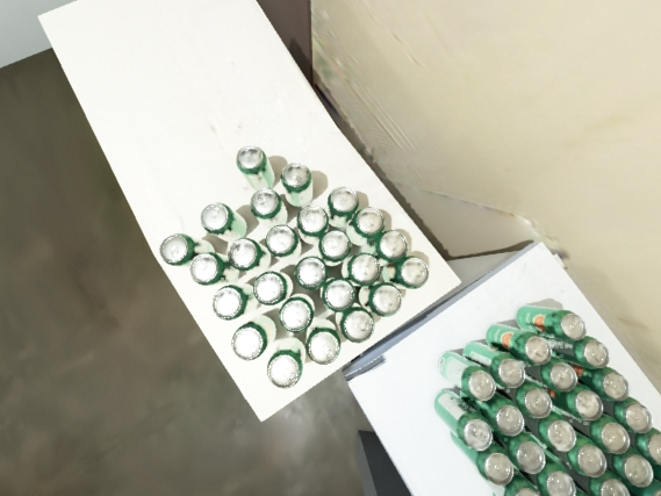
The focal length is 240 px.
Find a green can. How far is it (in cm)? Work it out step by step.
Location: (267, 294)
Opposite edges: (272, 270), (272, 305)
Size in the image = 305 - 270 = 35 px
Physical size: about 6.4 cm
Distance = focal length * physical size / size in the image = 240 * 6.4 / 35 = 43.9 cm
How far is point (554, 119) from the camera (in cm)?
55.9
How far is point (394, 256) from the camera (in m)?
0.475
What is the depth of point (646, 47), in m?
0.398
